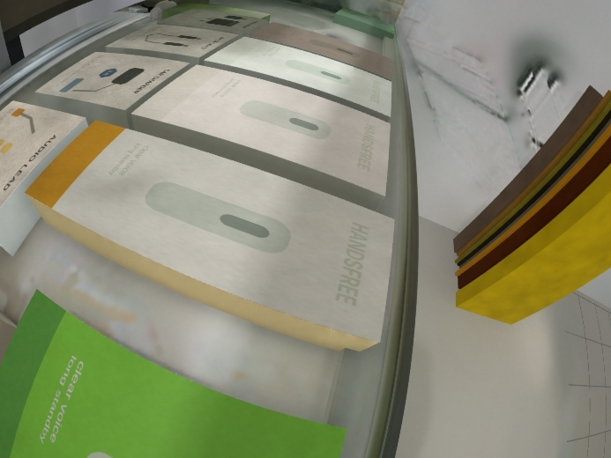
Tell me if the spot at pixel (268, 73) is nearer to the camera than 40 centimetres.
yes
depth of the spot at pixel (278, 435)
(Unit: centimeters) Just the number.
8.0
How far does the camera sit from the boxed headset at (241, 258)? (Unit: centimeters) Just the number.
11.8
